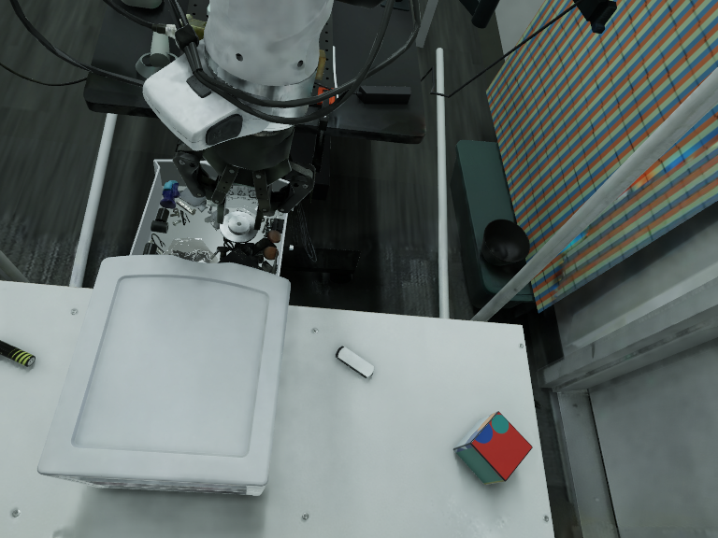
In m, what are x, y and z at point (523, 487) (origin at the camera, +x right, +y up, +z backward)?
(0.208, -0.277, -0.633)

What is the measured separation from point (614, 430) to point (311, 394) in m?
1.202

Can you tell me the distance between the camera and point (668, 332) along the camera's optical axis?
3.789ft

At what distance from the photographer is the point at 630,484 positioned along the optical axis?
1.383 meters

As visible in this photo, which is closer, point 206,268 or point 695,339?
point 206,268

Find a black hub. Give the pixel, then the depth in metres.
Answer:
[387, 94], 0.933 metres

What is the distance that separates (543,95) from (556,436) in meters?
1.063

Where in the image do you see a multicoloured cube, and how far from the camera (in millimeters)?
[485, 458], 581 millimeters

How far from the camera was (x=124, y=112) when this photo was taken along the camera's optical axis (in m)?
0.852

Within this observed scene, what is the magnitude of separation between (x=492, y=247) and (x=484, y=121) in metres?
0.782

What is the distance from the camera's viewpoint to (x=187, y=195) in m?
0.584

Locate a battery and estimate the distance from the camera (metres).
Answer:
(23, 360), 0.567 metres

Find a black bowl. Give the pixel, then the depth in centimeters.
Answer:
(500, 238), 159.5 centimeters

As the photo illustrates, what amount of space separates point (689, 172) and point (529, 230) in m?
0.555

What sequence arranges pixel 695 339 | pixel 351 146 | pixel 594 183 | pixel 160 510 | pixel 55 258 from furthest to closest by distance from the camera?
pixel 351 146
pixel 55 258
pixel 594 183
pixel 695 339
pixel 160 510

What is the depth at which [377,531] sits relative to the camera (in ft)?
1.887

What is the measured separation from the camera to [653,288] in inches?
46.86

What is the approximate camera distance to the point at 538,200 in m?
1.533

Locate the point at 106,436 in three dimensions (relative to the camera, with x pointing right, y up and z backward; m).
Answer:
(-0.208, -0.138, -0.410)

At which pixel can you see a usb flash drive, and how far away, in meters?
(359, 363), 0.652 meters

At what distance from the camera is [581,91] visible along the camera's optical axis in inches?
54.16

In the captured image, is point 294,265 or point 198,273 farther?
point 294,265
